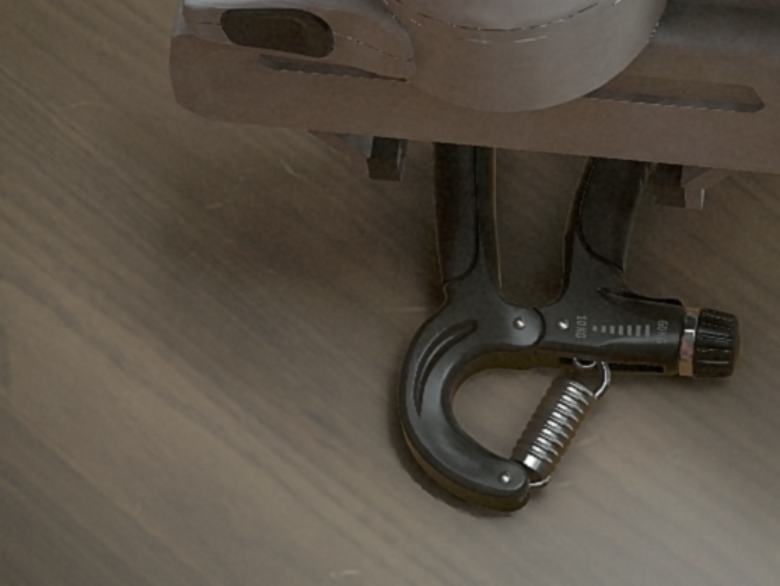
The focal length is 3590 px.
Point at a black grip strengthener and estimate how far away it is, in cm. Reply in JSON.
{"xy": [465, 184], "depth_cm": 110.3}
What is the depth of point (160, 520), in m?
1.083
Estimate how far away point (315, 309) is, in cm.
111.2
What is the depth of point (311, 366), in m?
1.104
